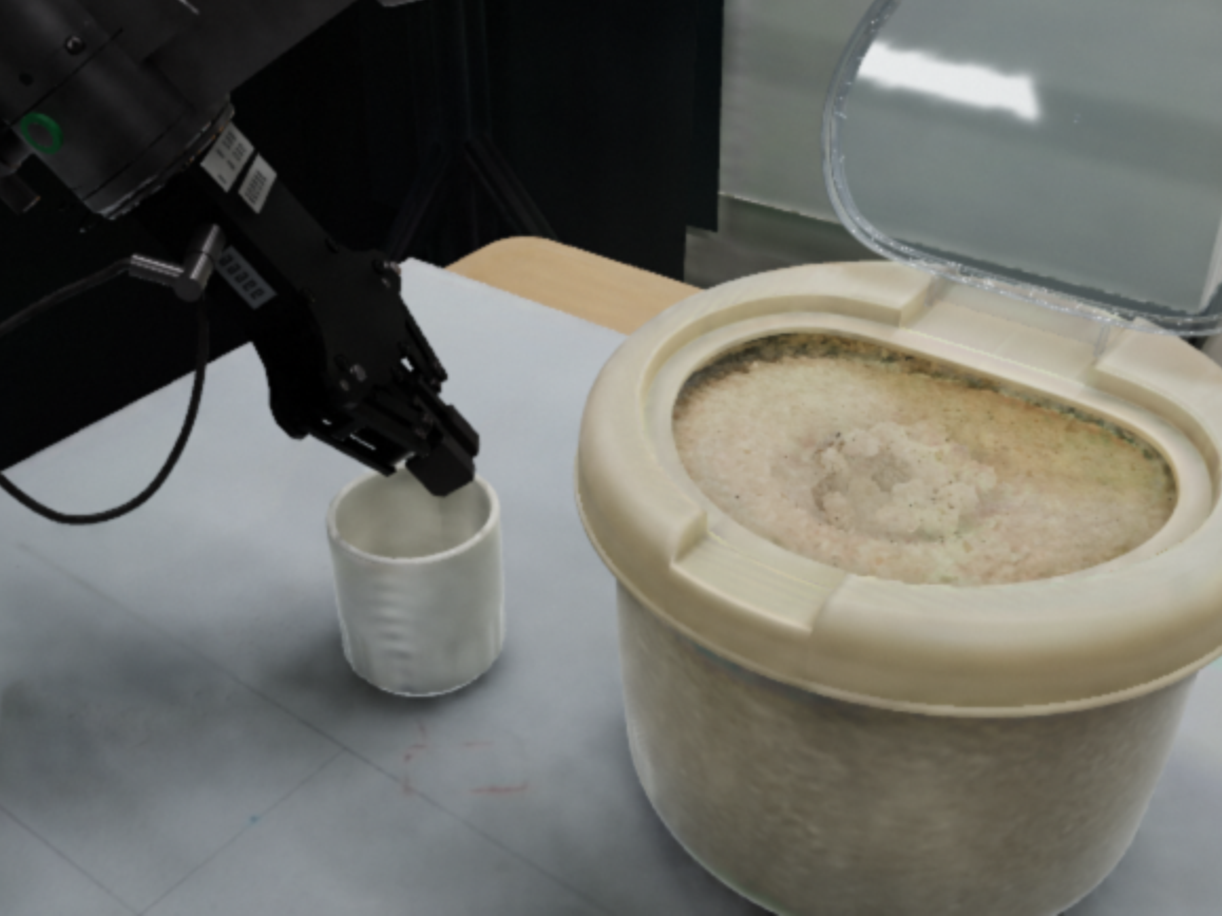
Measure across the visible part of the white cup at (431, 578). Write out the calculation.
Real size ≈ 6.1 cm
Edge pixels: (333, 585), (502, 573)
Size in the image = √((502 - 333)² + (585 - 573)²) = 169 px
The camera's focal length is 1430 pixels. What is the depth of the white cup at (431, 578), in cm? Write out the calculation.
Depth = focal length × real size / size in the image = 1430 × 6.1 / 169 = 51.6 cm
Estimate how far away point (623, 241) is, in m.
1.768
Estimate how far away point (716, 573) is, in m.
0.364
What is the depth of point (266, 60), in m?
0.418
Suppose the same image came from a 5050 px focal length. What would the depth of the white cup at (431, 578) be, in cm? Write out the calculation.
Depth = focal length × real size / size in the image = 5050 × 6.1 / 169 = 182.3 cm
